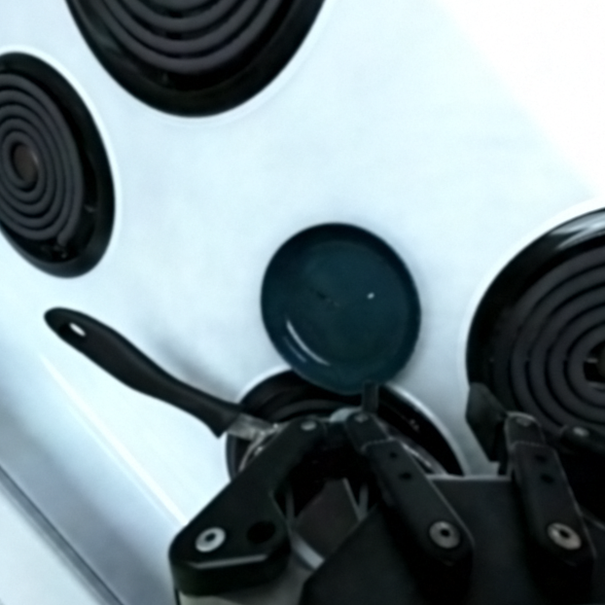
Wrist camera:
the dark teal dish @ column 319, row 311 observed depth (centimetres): 26
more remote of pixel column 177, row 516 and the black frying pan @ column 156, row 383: pixel column 177, row 516
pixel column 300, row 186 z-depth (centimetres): 25
